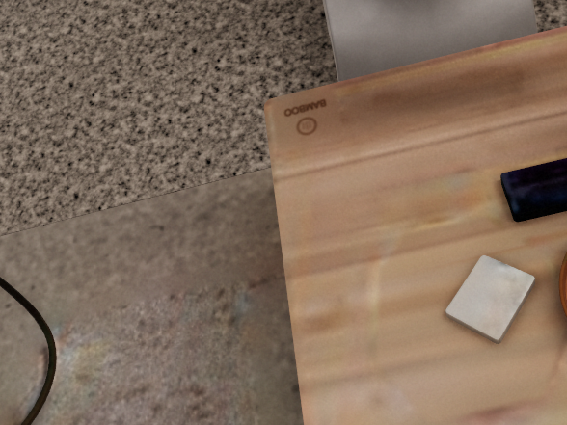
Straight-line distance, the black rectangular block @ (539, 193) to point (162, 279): 3 feet.
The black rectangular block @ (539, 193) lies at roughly 4 feet from the camera.
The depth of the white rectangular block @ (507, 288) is 4 feet.
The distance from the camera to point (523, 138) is 4 feet.
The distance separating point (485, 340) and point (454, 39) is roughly 2 feet.
